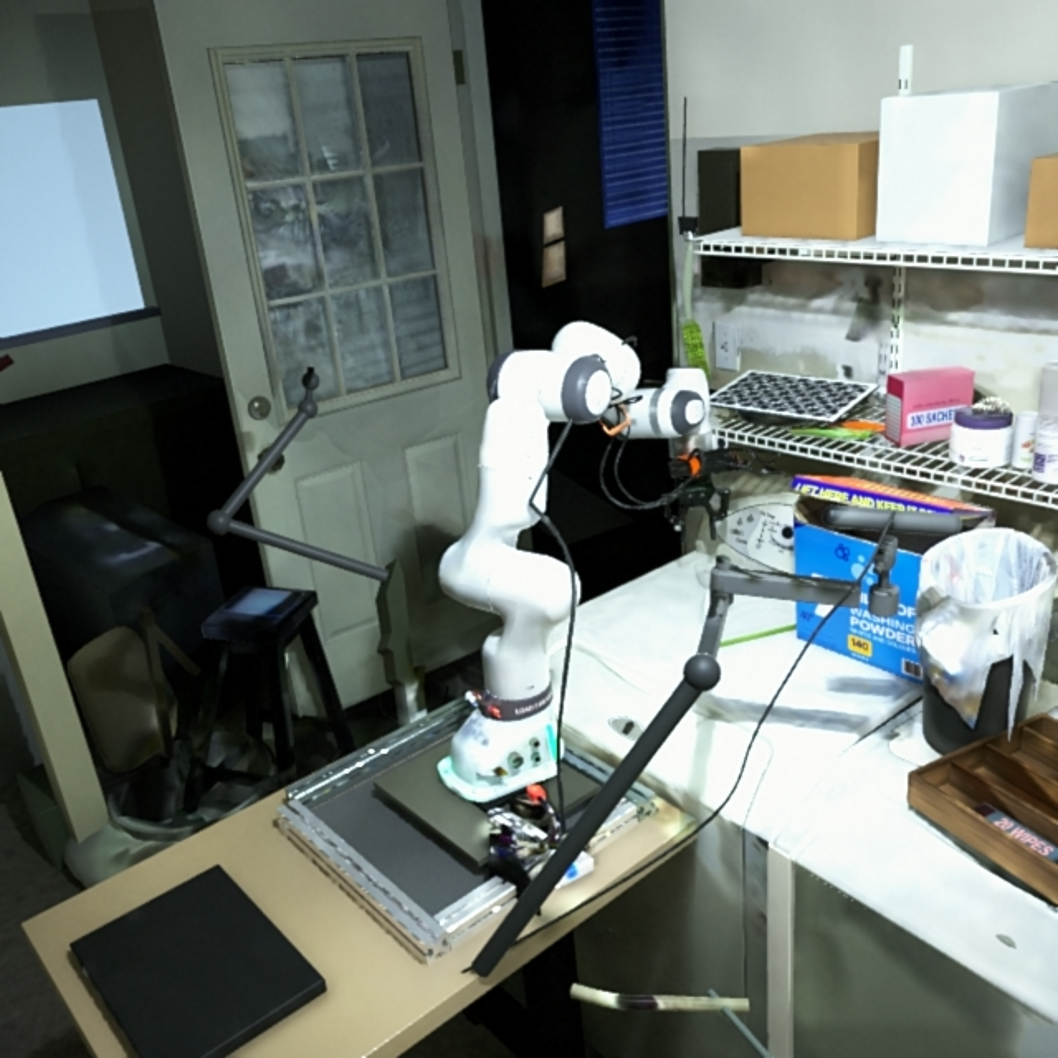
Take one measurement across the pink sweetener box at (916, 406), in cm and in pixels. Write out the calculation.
Actual size ≈ 15.7 cm
Opposite edges: (886, 411), (971, 399)
Apparent size = √((971 − 886)² + (411 − 399)²) = 86 px
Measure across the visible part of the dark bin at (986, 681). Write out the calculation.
Actual size ≈ 19.4 cm
Opposite edges: (914, 633), (1044, 651)
Apparent size = √((1044 − 914)² + (651 − 633)²) = 131 px
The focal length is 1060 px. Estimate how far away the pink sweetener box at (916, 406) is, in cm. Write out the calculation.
Distance = focal length × actual size ÷ apparent size = 1060 × 15.7 ÷ 86 = 193.5 cm
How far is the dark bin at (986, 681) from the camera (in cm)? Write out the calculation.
Distance = focal length × actual size ÷ apparent size = 1060 × 19.4 ÷ 131 = 157.0 cm
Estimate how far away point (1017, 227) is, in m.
1.795
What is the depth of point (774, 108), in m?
2.252
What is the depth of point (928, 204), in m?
1.782
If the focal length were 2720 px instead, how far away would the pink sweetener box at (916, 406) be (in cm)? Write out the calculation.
Distance = focal length × actual size ÷ apparent size = 2720 × 15.7 ÷ 86 = 496.6 cm
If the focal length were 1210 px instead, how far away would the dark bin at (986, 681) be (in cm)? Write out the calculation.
Distance = focal length × actual size ÷ apparent size = 1210 × 19.4 ÷ 131 = 179.2 cm
